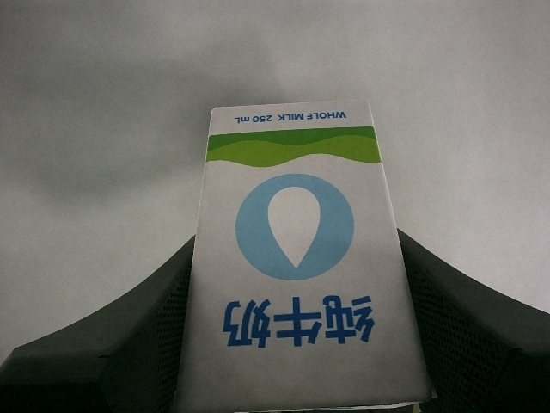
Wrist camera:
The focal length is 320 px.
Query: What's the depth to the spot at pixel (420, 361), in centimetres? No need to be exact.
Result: 8 centimetres.
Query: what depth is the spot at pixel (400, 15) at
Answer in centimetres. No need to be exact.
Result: 18 centimetres.
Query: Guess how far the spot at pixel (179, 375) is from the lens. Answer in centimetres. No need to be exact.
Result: 8 centimetres.
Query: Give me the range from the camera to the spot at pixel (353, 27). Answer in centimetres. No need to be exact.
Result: 17 centimetres.
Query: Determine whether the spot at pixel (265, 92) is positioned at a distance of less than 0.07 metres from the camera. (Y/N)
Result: N.
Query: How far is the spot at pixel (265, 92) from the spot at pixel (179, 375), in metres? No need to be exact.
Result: 0.14 metres.
